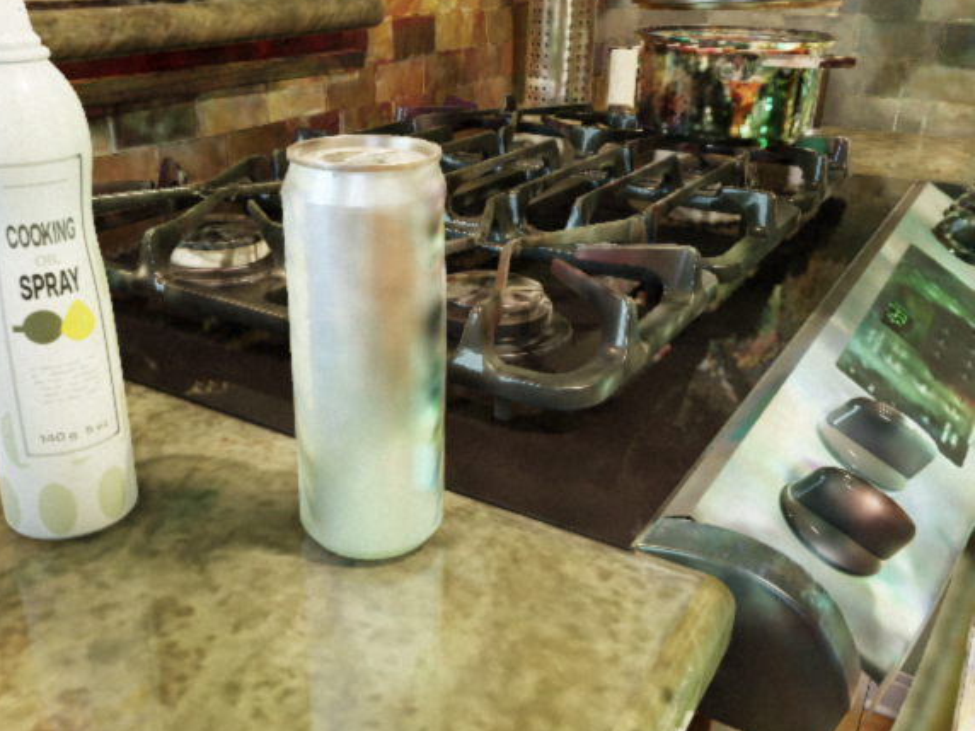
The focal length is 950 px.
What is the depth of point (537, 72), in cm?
136.5
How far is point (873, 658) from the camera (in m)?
0.377
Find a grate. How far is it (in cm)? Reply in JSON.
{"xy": [684, 266], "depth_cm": 55.9}
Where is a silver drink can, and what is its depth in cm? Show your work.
Position in the image: (355, 379)
Endpoints: (363, 134), (363, 558)
Size in pixels = 558 - 134 = 424 px
Real size ≈ 15.8 cm
Distance from the camera = focal length · real size / size in pixels = 950 · 15.8 / 424 = 35.4 cm
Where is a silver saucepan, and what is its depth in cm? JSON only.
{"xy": [713, 79], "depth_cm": 81.7}
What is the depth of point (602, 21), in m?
1.419
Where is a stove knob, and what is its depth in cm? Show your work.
Position in the image: (861, 522)
Endpoints: (802, 478), (886, 561)
Size in pixels = √((886 - 802)² + (561 - 478)²) = 118 px
Real size ≈ 5.0 cm
Distance from the camera = focal length · real size / size in pixels = 950 · 5.0 / 118 = 40.3 cm
